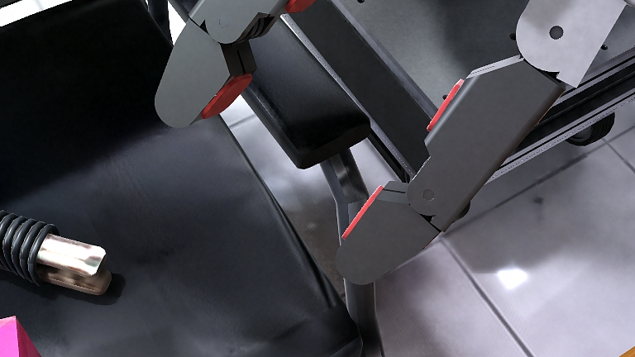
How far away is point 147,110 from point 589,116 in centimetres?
72.1

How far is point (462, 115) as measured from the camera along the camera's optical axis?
0.350 metres

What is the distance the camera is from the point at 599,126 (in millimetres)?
1313

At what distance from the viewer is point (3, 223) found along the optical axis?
55.9 cm

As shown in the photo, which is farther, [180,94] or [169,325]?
[169,325]

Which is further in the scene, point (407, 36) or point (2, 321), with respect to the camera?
point (407, 36)

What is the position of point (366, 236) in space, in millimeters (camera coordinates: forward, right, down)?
(381, 25, 30)

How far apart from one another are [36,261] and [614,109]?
36.59 inches

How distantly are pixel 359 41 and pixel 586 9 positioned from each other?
29.06 inches

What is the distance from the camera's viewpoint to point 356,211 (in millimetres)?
500

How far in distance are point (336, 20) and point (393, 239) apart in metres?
0.751

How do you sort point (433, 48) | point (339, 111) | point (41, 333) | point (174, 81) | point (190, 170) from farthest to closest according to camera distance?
point (433, 48), point (190, 170), point (41, 333), point (339, 111), point (174, 81)

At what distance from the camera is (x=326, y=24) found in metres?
1.121

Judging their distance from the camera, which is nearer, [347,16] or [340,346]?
[340,346]

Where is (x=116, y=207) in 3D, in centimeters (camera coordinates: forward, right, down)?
(63.5, -17.0, 2.5)

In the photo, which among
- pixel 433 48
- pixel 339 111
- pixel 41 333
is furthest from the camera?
pixel 433 48

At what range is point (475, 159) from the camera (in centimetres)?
35.3

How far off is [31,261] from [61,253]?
2.2cm

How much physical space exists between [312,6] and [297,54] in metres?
0.648

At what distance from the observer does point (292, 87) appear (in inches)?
19.41

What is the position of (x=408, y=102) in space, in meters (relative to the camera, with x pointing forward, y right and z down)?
(1.000, 0.122, -0.102)

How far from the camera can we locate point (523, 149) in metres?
1.083

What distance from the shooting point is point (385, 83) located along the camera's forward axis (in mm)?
1036
